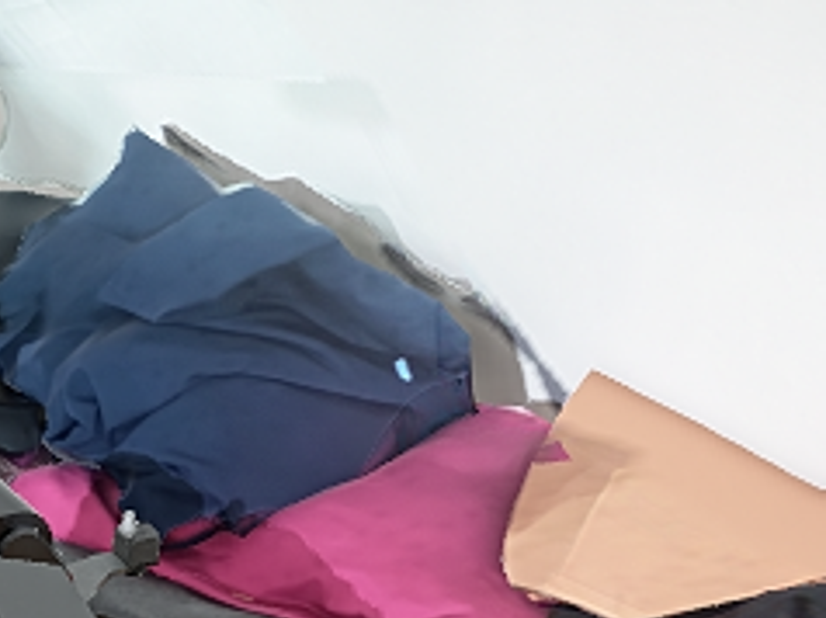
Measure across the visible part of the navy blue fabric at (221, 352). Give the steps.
Physical size ≈ 25.3 cm
Endpoints: (111, 475), (332, 229)
Size in the image = √((332 - 111)² + (475 - 229)²) = 331 px
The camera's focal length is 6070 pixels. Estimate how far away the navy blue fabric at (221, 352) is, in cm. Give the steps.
Distance = focal length · physical size / size in the image = 6070 · 25.3 / 331 = 464.0 cm
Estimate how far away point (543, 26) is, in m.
4.373
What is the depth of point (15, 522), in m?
4.111
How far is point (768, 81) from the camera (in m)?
4.235
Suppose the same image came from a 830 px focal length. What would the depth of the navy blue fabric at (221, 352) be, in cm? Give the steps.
Distance = focal length · physical size / size in the image = 830 · 25.3 / 331 = 63.4 cm
